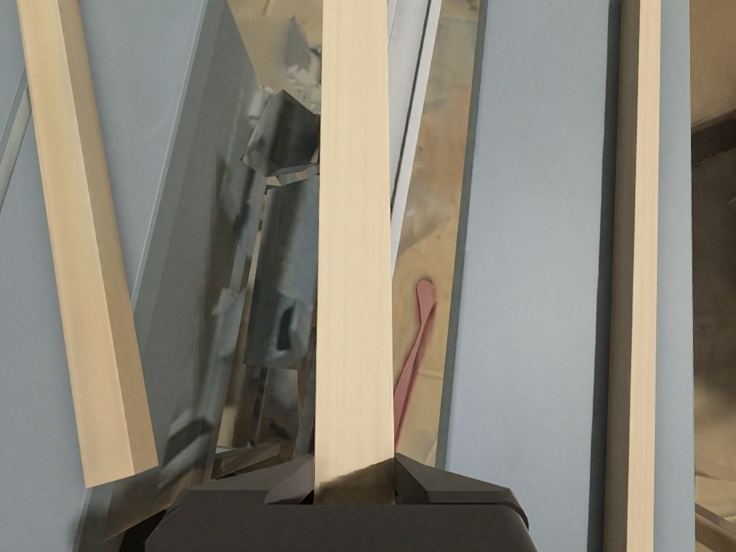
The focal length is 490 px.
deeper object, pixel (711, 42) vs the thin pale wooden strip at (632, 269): Pixel (711, 42)
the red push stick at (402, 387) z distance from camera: 44 inches
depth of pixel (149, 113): 12 inches
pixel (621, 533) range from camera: 9 inches
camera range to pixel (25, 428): 10 inches
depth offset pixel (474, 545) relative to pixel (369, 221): -4 inches
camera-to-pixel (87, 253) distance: 10 inches
